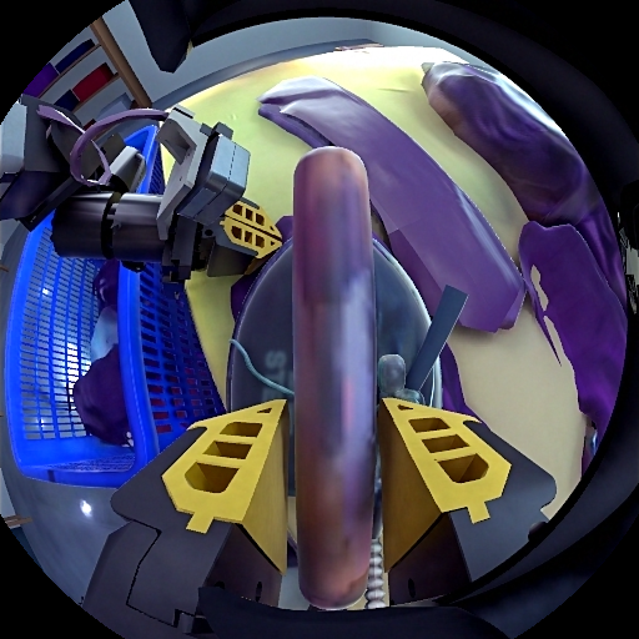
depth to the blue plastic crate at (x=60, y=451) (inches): 11.5
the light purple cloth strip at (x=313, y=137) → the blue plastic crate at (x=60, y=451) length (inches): 29.0
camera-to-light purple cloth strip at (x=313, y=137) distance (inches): 10.3
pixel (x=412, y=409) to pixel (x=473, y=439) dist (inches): 1.0
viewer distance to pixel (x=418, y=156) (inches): 9.5
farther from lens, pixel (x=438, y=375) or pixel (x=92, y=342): pixel (x=92, y=342)
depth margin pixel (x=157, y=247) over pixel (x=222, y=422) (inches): 3.6
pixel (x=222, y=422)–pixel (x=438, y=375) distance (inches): 6.1
